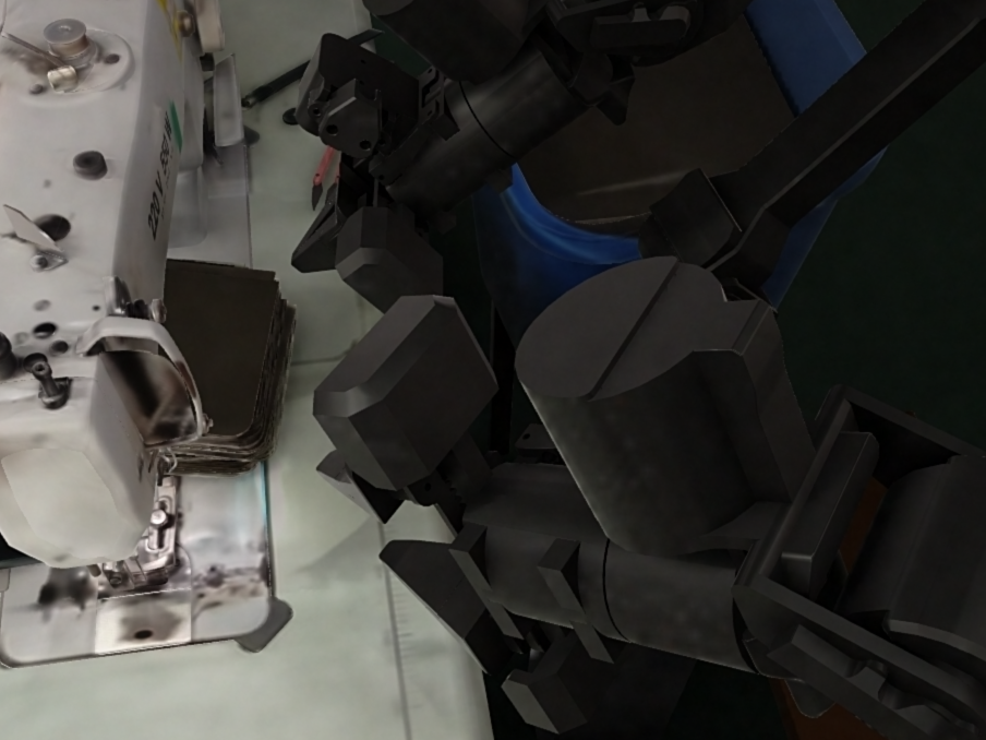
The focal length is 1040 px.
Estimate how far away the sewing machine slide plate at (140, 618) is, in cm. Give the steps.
True size ≈ 6.2 cm
Edges: (96, 627), (190, 615)
Apparent size = √((190 − 96)² + (627 − 615)²) = 95 px
Depth = focal length × true size ÷ apparent size = 1040 × 6.2 ÷ 95 = 67.9 cm
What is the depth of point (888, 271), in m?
1.887
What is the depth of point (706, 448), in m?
0.266
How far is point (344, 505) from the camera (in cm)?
74.0
